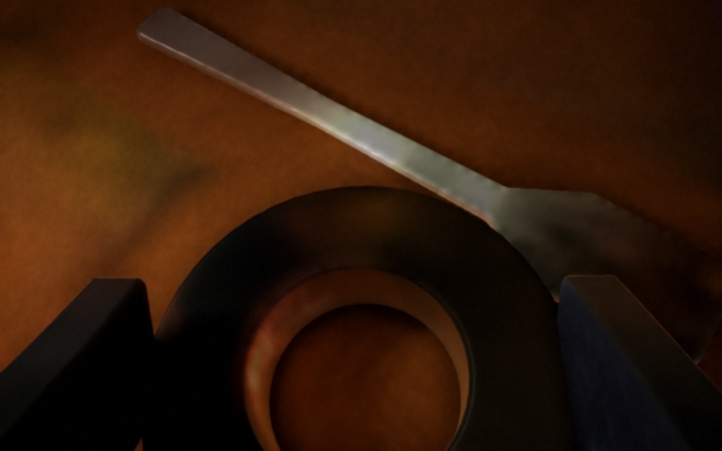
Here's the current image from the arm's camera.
**Quick one: depth of point (422, 38) in cm?**
14.1 centimetres

**Need depth of point (435, 426) from the camera. Give it in cm.**
9.8 centimetres

**Checking: how far is point (676, 443) from my camera right now in cm?**
5.3 centimetres

**Estimate how far point (501, 418) lies from point (435, 426) in the physical scene. Give it in cm.**
2.1 centimetres

**I need to know which of point (598, 38) and point (310, 219) is farther from the camera.**
Point (598, 38)

**closer to camera: point (501, 418) or point (577, 108)?**
Point (501, 418)

